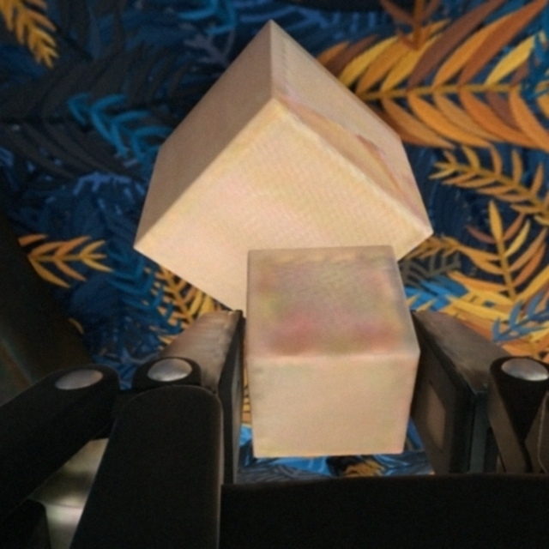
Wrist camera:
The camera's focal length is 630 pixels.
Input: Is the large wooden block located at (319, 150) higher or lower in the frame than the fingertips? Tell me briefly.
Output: The large wooden block located at (319, 150) is higher in the frame.
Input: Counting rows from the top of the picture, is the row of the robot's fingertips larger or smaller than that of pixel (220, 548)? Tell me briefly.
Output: The row number is smaller for the robot's fingertips.
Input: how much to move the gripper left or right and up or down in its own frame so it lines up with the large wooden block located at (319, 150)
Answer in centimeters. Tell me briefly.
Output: You'd move 0.1 cm to the right and 3.7 cm up.
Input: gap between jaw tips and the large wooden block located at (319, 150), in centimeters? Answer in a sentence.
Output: From the fingertips, the distance to the large wooden block located at (319, 150) comes to 5.5 cm.
